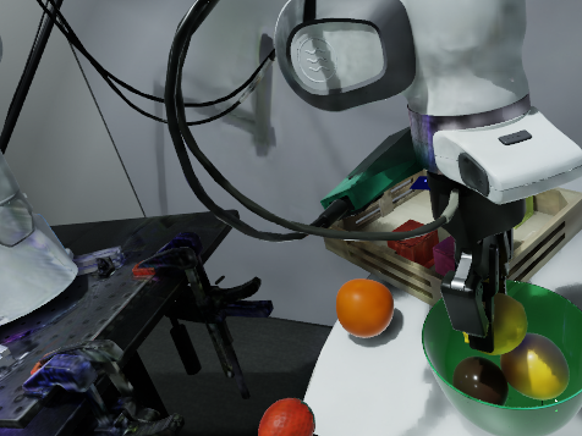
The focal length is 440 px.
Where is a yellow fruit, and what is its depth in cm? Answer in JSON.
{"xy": [521, 370], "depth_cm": 40.1}
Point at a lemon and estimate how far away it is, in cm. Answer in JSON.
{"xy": [511, 312], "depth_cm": 39.4}
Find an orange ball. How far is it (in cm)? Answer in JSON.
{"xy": [369, 298], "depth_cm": 51.2}
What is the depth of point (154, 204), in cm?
171.7
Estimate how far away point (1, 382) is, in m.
0.496
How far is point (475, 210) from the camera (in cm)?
32.8
